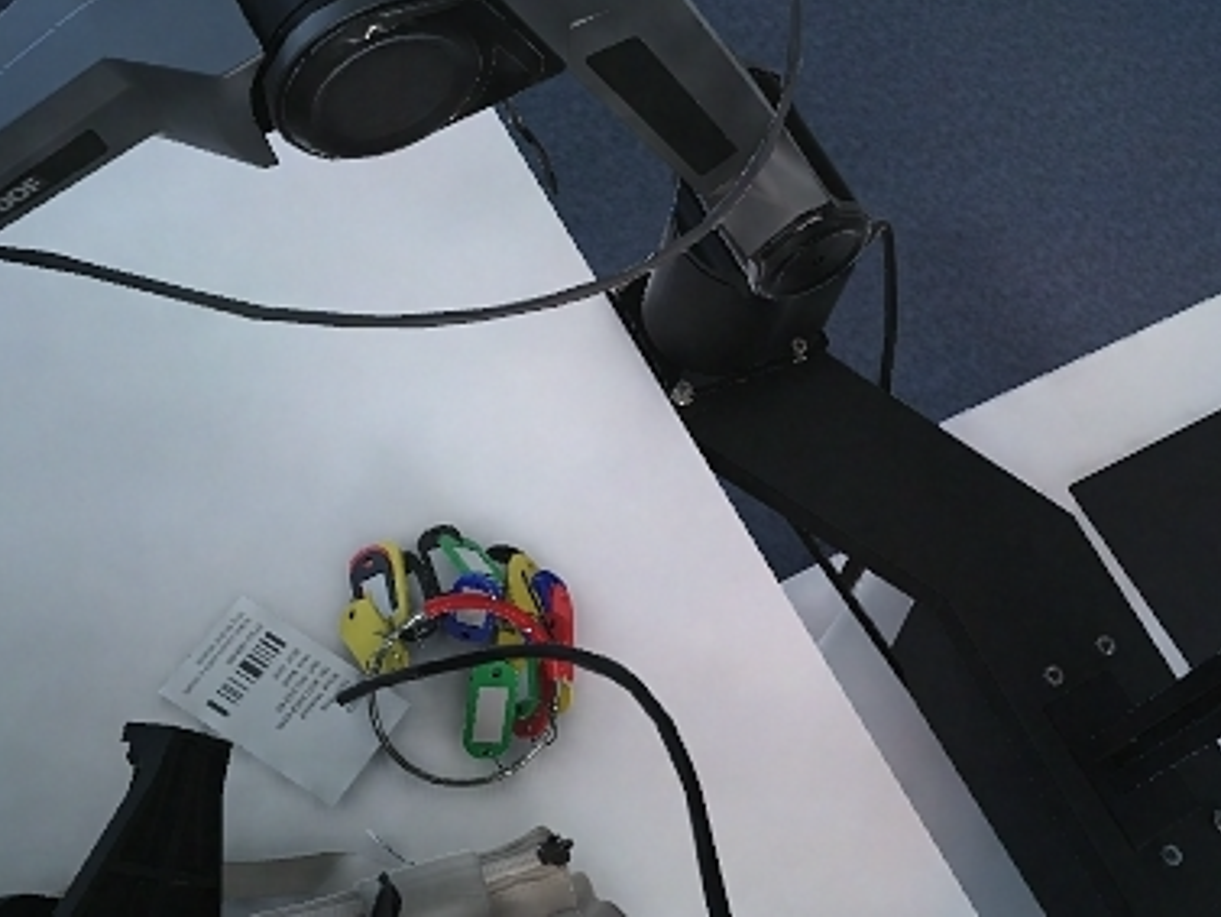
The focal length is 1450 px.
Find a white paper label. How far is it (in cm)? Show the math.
Pixel: (299, 727)
Opposite edges: (200, 642), (371, 756)
Size in pixels = √((371 - 200)² + (756 - 642)²) = 206 px
Real size ≈ 9.0 cm
Depth = focal length × real size / size in pixels = 1450 × 9.0 / 206 = 63.3 cm
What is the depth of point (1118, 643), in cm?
74.2
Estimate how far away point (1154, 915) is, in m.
0.680
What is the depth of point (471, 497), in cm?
69.3
